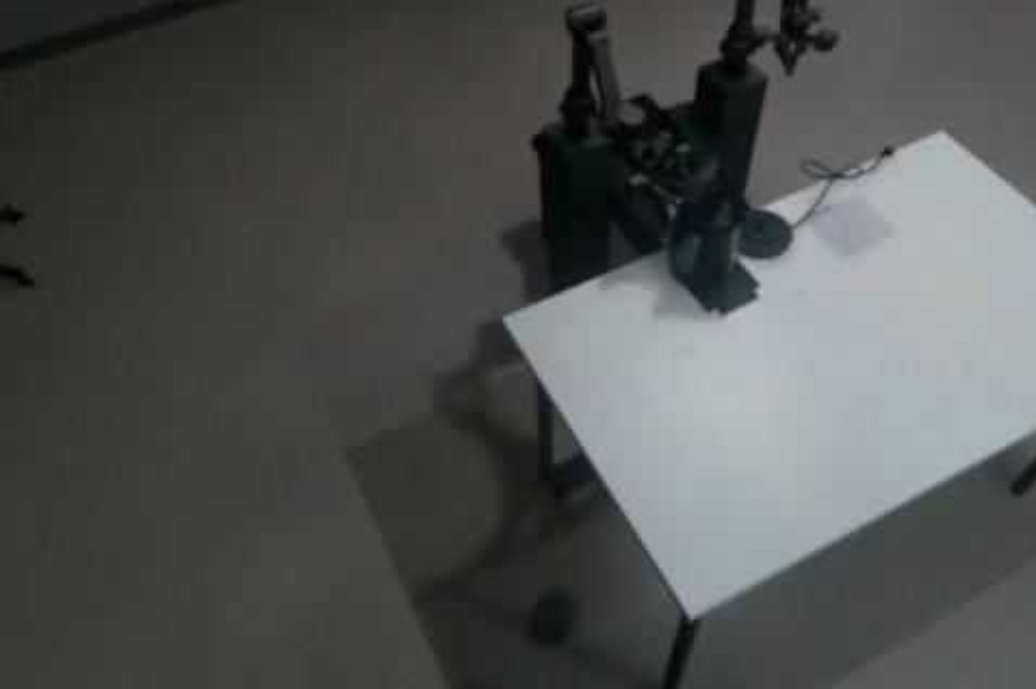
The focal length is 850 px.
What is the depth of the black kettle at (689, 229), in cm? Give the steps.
Real size ≈ 18.8 cm
Opposite edges: (661, 240), (741, 210)
Size in the image = √((741 - 661)² + (240 - 210)²) = 85 px
Distance = focal length · real size / size in the image = 850 · 18.8 / 85 = 188.0 cm
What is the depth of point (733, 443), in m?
1.701
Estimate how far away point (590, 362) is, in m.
1.829
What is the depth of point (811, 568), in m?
2.322
